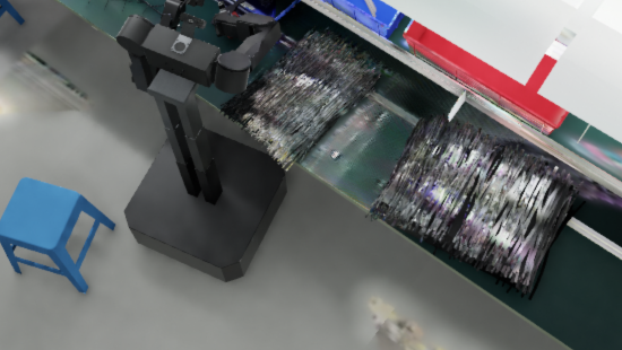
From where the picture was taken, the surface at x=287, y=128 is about 11.3 feet away.
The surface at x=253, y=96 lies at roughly 11.5 feet from the camera.
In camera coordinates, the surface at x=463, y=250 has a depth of 10.2 feet.
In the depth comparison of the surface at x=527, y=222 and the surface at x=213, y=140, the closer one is the surface at x=527, y=222.
